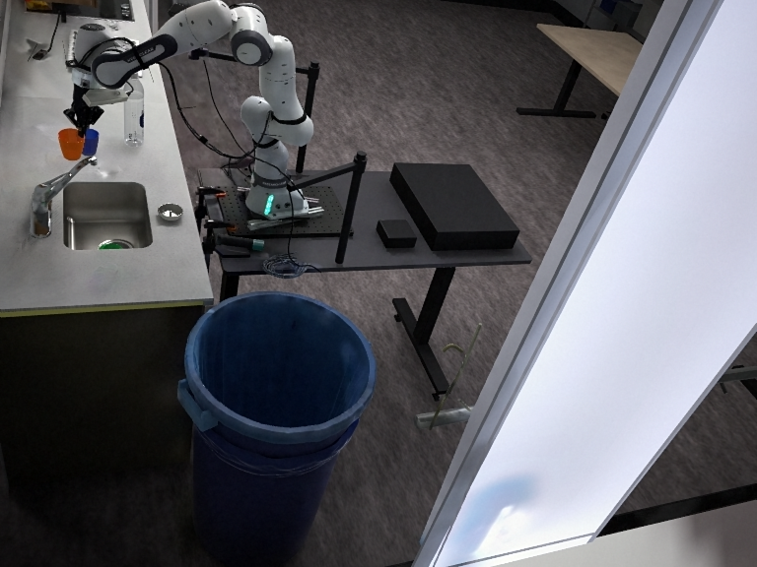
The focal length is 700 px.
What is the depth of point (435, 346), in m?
3.48
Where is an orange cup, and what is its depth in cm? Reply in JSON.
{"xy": [68, 146], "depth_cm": 215.1}
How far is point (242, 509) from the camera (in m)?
2.14
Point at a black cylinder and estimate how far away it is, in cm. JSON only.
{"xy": [220, 239], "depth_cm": 233.0}
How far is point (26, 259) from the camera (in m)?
2.08
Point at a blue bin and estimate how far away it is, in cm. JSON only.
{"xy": [287, 420], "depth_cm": 252.3}
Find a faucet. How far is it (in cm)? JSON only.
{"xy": [41, 212], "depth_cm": 222.1}
